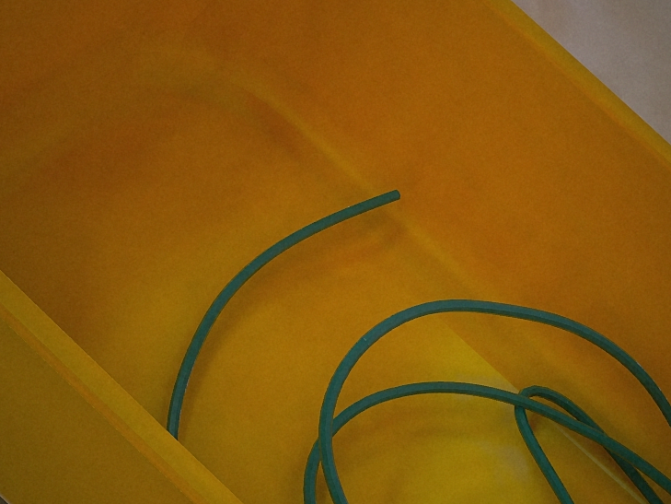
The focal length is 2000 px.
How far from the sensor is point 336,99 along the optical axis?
486 millimetres

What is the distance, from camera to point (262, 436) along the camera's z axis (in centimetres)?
43.7

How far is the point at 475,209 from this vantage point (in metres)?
0.480

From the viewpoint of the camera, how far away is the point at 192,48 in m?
0.485

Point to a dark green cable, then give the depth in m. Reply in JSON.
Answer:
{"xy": [317, 454], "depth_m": 0.432}

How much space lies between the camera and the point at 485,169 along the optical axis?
474mm

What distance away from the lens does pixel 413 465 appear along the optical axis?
0.452m

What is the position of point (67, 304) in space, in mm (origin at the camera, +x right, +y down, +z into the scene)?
(-58, 11, 433)

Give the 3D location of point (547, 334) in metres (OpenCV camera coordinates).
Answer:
(0.051, 0.020, 0.485)

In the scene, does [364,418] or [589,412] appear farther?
[589,412]

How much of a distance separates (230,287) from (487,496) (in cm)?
7.6

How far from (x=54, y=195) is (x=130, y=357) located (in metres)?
0.043

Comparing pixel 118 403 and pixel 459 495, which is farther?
pixel 459 495

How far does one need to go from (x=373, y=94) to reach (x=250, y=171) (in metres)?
0.035

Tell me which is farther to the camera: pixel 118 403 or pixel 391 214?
pixel 391 214

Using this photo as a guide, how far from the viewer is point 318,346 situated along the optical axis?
0.459 m

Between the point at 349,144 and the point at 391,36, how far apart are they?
3.2 centimetres

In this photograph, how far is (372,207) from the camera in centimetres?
47.8
